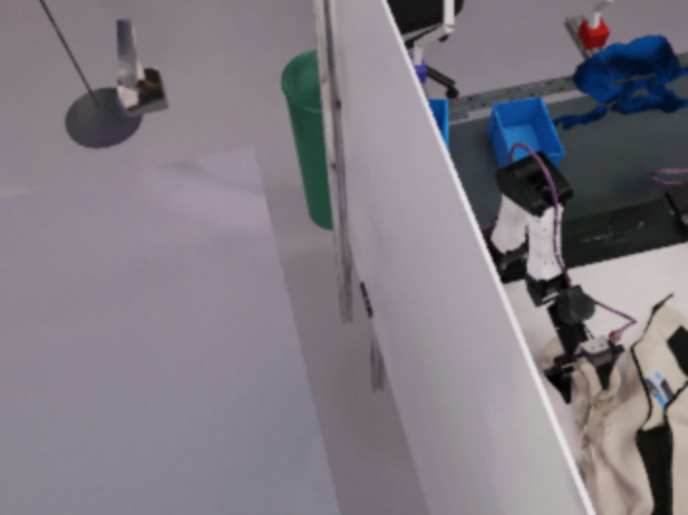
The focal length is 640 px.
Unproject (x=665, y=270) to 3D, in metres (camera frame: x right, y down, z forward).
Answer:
(0.815, 0.034, 1.587)

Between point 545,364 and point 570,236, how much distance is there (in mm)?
371

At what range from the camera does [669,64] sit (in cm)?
188.3

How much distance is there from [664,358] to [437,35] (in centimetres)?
100.1

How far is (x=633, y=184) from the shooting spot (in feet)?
5.617

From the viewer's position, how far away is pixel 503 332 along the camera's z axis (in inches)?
22.57

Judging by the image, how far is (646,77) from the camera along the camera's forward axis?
74.85 inches

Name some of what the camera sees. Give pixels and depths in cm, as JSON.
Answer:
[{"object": "crumpled blue cloth", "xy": [600, 79], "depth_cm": 183.2}]

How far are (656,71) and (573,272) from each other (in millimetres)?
755

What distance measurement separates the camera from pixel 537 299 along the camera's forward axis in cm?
134.0

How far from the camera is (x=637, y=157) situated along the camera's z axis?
1755 millimetres

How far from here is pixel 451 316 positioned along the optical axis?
758 millimetres

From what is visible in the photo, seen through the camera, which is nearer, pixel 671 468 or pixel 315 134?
pixel 671 468

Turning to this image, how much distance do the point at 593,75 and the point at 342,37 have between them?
106.0 centimetres

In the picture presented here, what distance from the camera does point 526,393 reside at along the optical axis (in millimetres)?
548

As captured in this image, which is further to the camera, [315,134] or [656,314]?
[315,134]

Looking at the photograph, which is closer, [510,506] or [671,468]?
[510,506]

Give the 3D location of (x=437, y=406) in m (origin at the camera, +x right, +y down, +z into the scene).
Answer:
(0.149, 0.232, 0.980)
